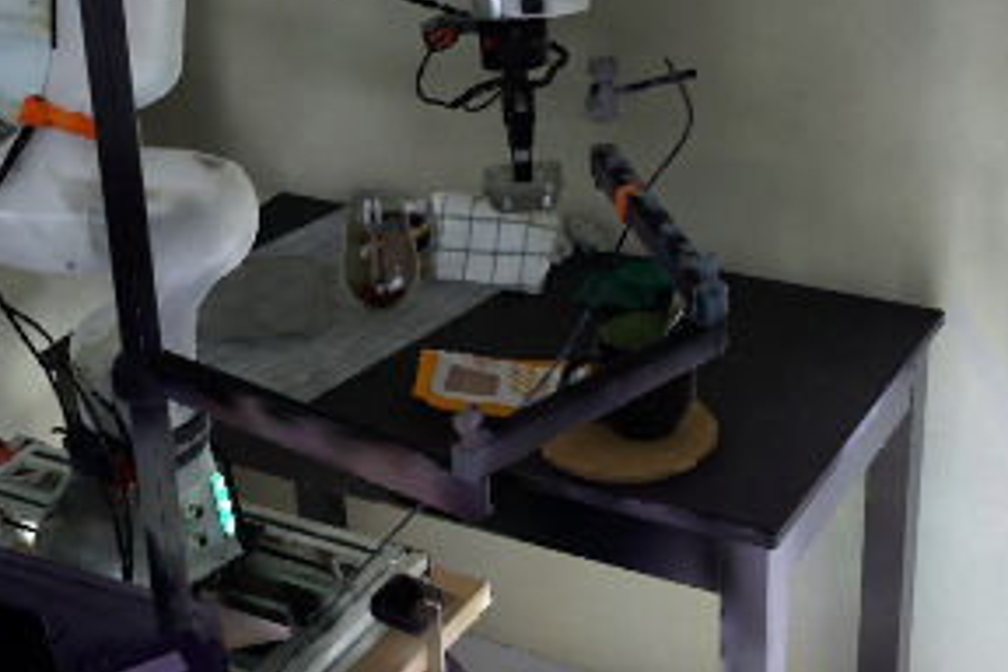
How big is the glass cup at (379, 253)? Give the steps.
Physical span ≈ 13.4 cm
Endpoints: (379, 200), (379, 314)
Span in the image = 314 - 200 = 114 px
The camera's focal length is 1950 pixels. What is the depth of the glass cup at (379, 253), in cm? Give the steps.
Depth = focal length × physical span / span in the image = 1950 × 13.4 / 114 = 229.2 cm
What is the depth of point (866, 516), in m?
2.28
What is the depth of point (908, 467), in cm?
221.7
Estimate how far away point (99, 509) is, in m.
1.72
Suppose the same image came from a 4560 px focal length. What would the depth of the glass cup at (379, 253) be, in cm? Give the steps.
Depth = focal length × physical span / span in the image = 4560 × 13.4 / 114 = 536.0 cm
